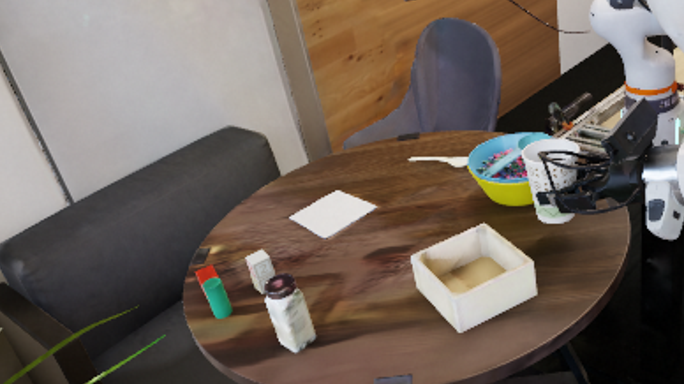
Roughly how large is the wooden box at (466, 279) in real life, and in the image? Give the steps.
Actual size ≈ 15.6 cm
Edges: (426, 299), (521, 252)
Apparent size = √((521 - 426)² + (299 - 252)²) = 106 px
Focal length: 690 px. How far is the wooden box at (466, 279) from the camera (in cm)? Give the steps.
Depth = focal length · actual size / apparent size = 690 · 15.6 / 106 = 101.5 cm
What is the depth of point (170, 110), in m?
2.45
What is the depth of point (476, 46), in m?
2.92
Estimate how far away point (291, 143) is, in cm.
289.6
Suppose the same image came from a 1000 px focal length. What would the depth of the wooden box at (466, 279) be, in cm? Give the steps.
Depth = focal length · actual size / apparent size = 1000 · 15.6 / 106 = 147.2 cm
